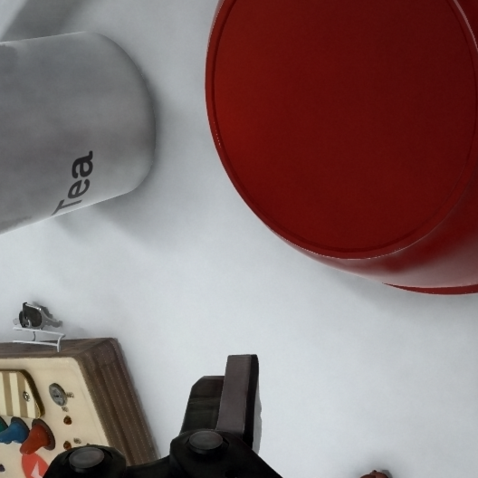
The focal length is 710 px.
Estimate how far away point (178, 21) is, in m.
0.307
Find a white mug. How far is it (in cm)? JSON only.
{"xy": [34, 145], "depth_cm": 28.9}
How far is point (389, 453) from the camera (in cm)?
32.0
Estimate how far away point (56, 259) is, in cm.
43.4
